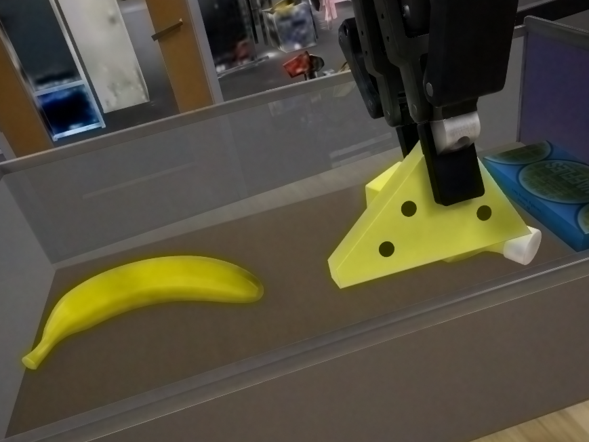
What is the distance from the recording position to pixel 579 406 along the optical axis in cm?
26.2

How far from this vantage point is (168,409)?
178mm

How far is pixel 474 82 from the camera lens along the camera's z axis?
6.63 inches

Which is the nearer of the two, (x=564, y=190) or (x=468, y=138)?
(x=468, y=138)

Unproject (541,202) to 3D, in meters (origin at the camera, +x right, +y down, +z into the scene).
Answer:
(0.199, -0.015, 0.376)

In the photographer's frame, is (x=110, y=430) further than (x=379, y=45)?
No

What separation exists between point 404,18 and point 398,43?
0.041 feet

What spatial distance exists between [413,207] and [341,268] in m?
0.042

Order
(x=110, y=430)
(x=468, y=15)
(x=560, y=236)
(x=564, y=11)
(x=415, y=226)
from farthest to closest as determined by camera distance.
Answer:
(x=564, y=11), (x=560, y=236), (x=415, y=226), (x=110, y=430), (x=468, y=15)

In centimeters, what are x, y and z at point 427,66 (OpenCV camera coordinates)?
(4.9, -5.7, 17.1)

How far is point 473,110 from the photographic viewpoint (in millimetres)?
186

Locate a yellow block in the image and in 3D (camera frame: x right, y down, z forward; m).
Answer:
(390, 232), at (0.042, 0.005, 0.208)

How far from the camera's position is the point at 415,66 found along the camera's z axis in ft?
0.611

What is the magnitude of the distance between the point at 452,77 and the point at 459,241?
80mm

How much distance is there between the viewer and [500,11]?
0.505ft

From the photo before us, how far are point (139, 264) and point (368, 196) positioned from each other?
0.639ft

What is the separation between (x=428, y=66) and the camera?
17.0 cm

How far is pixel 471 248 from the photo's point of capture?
0.215 m
